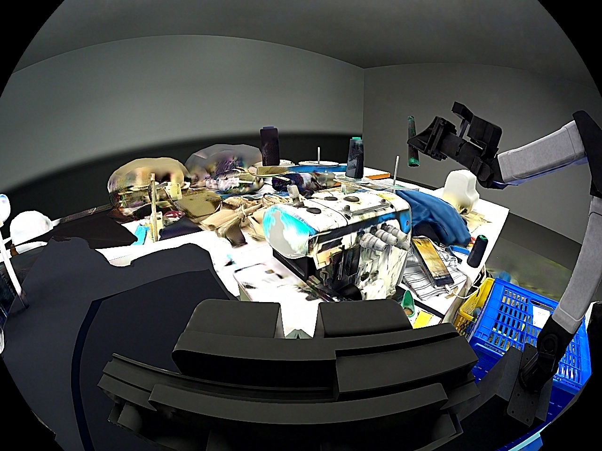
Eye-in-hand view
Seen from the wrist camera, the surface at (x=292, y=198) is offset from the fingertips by 0.6 centimetres left.
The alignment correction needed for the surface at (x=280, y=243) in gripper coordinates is 2.5 centimetres left and 2.5 centimetres down.
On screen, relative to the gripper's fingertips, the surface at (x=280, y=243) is higher.
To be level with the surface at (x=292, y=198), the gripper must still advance 20.3 centimetres.
